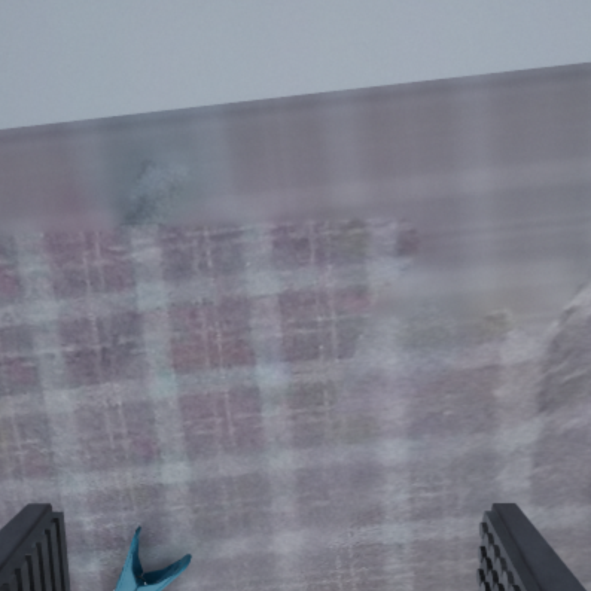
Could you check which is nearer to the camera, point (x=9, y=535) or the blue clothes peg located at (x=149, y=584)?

Point (x=9, y=535).

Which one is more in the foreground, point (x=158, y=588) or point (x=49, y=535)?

Point (x=49, y=535).

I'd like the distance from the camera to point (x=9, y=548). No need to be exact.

11 cm.

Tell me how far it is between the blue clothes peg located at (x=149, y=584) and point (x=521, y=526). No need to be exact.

21 cm.

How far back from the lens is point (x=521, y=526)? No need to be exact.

12 cm.

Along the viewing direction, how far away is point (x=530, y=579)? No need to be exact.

10 cm.

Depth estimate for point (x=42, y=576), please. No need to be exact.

12 cm.

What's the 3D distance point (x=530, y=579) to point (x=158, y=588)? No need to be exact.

22 cm.

